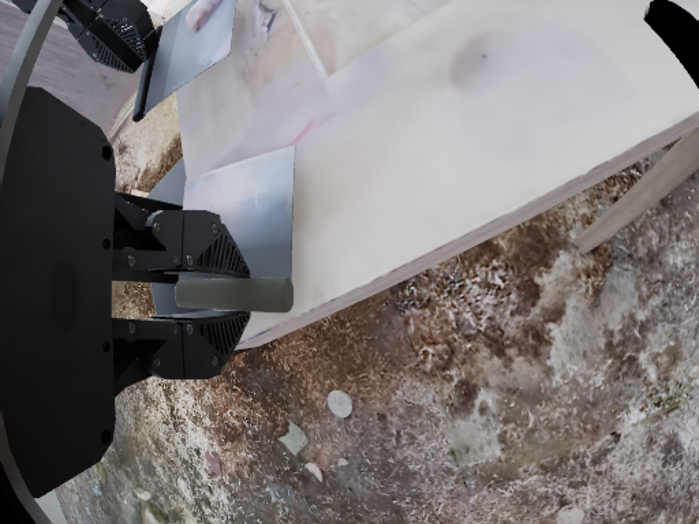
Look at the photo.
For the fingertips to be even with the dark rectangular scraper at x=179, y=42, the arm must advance 0.026 meters.
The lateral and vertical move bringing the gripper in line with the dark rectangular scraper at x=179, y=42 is 0.086 meters to the left and 0.224 meters up.
